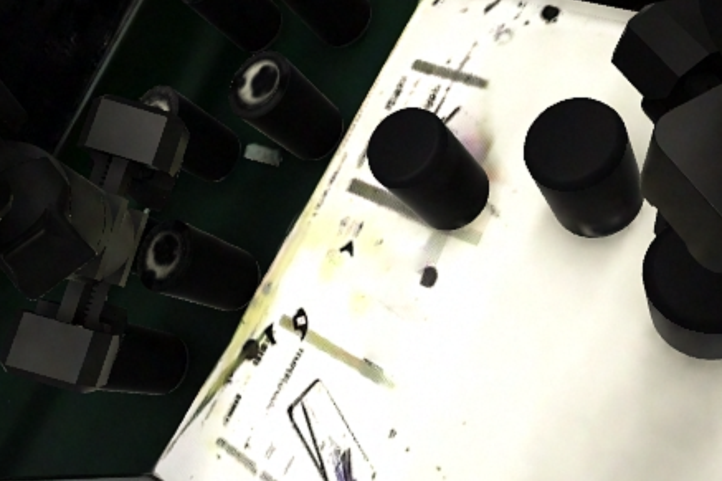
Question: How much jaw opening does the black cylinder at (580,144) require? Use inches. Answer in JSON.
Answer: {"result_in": 2.2}

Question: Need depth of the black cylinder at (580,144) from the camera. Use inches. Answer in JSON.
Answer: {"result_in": 13.8}

